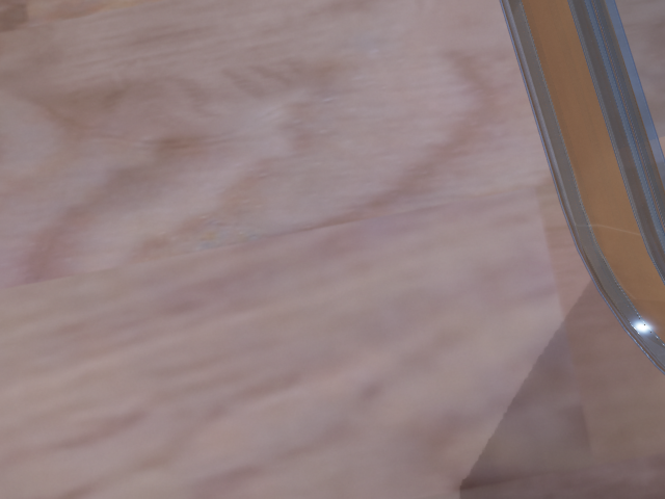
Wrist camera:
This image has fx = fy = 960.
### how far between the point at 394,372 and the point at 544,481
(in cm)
About 3.3cm, straight-line.

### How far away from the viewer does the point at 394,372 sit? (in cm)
Its depth is about 17.7cm.

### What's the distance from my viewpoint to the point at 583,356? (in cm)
Roughly 17.6cm.

